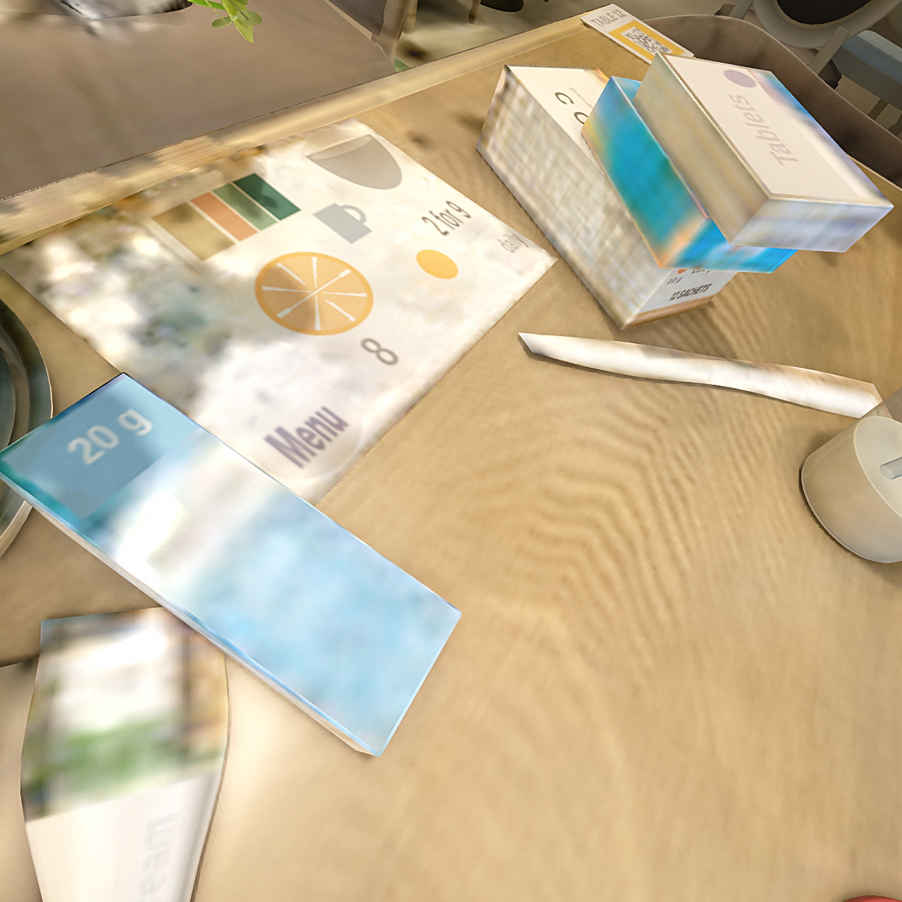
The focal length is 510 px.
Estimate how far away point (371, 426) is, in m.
0.199
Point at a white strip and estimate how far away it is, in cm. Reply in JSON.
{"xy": [750, 375], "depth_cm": 28.5}
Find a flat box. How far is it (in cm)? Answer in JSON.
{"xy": [731, 169], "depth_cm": 19.6}
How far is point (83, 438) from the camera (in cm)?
12.6
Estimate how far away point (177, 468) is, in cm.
12.9
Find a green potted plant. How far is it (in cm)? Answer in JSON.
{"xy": [238, 6], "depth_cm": 20.3}
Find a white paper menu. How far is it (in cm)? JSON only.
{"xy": [316, 270], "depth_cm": 23.3}
